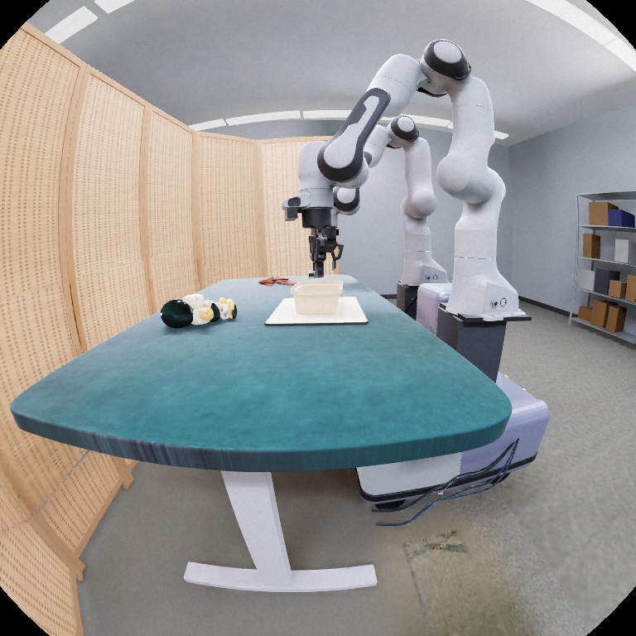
Prompt: How far is the beige food container at (x=307, y=296) from me, looking through this camera? (in meters)
Response: 0.650 m

Prompt: Can you estimate how far the point at (x=349, y=567) is from the beige food container at (x=307, y=296)? (in meters)
Response: 0.801 m

Prompt: Looking at this photo, what's the depth of the white board at (x=286, y=318)? (in meters)
Response: 0.641 m

Prompt: Say whether the point at (x=127, y=92) is located less than 0.6 m from the camera that shot this. Write 1 for yes and 0 for no.
Response: 0

